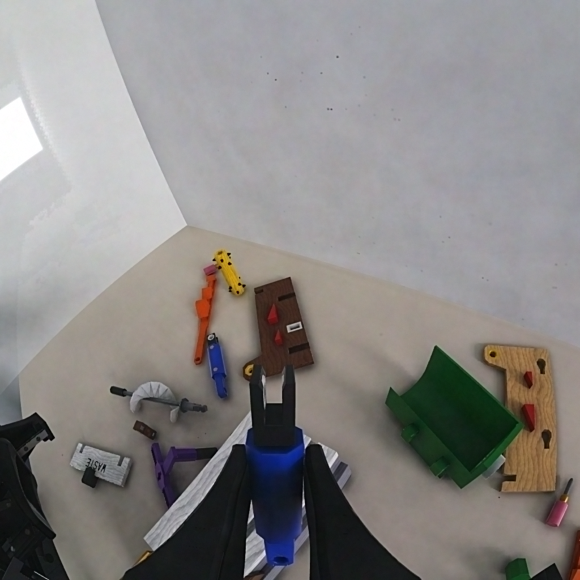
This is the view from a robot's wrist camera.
### 20 inches — is the tan wall at [520, 371] closer than that to the camera?
yes

### 2 inches — is the cylinder at [273, 479] closer than that to the camera?
no

### 20 inches — is the trough at [454, 443] closer than that to the camera?
yes

### 10 inches — is the drum at [238, 286] closer than that to the camera?
no

### 30 inches — is the orange bar at [207, 301] closer than that to the camera?
yes

### 7 inches — is the brown wall at [293, 343] closer than that to the camera?
no

